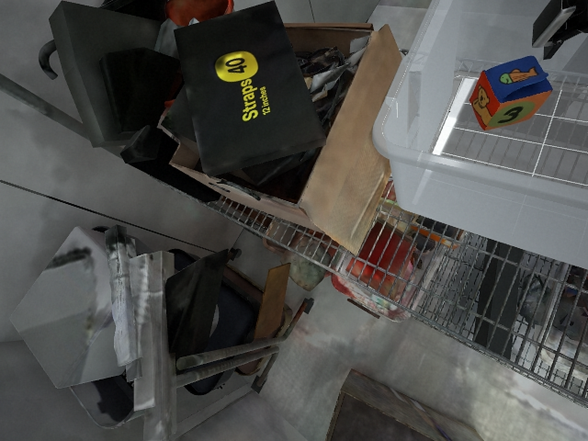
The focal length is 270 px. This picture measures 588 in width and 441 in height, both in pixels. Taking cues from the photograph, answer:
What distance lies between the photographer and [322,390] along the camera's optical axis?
3.631 ft

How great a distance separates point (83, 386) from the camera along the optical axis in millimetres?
594

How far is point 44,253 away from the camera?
702mm

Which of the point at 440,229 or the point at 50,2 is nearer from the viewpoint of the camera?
the point at 50,2

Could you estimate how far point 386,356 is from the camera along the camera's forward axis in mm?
1077

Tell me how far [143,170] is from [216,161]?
22.4cm

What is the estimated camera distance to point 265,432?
3.199ft

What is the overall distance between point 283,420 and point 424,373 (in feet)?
1.952

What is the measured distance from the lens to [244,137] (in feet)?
1.180

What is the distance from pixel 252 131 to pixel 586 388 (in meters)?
0.584

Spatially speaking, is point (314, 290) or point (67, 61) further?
point (314, 290)

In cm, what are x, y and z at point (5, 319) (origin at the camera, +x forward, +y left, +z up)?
(69.0, 74.0, -25.3)

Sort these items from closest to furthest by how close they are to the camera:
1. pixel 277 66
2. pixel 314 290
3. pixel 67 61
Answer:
pixel 277 66 < pixel 67 61 < pixel 314 290

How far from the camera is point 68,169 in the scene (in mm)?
668

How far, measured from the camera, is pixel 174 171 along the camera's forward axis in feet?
1.702

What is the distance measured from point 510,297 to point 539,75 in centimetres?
65.8

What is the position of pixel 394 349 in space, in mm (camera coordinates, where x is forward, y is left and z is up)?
(1075, -401, -515)
